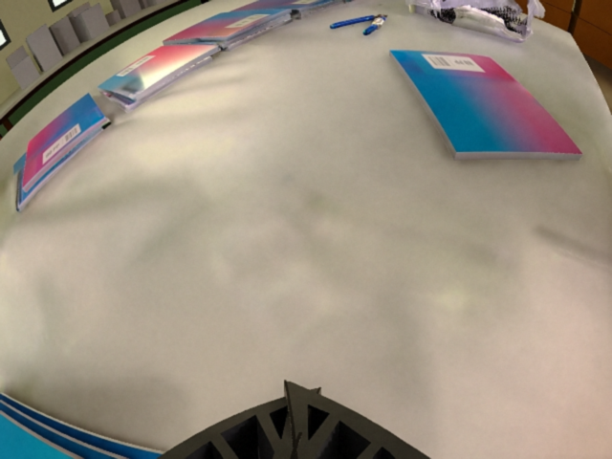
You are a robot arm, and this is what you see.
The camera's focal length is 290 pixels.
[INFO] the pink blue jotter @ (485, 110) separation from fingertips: 25.6 cm.
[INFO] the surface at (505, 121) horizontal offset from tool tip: Right 17.1 cm.
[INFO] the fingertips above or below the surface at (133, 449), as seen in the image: Above.
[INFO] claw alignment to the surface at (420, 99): Right 10.4 cm / up 17.4 cm.
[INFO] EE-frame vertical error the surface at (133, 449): Down 5.6 cm.
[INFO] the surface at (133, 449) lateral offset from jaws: Left 8.2 cm.
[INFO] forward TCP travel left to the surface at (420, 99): 14.6 cm.
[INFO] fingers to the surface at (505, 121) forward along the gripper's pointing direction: 11.3 cm.
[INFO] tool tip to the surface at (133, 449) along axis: 2.4 cm.
